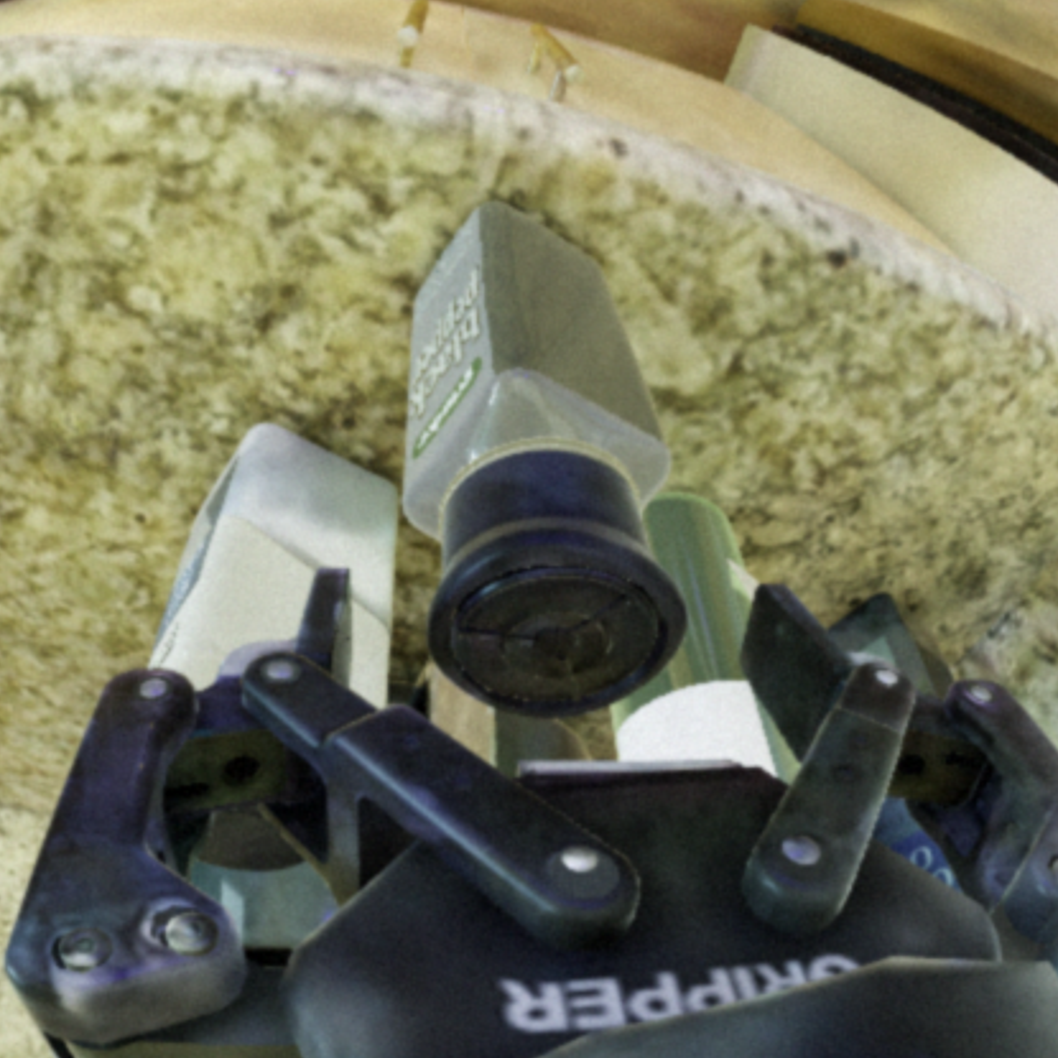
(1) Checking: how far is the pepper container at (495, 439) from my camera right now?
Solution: 0.173m.
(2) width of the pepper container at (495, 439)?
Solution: 0.067m.
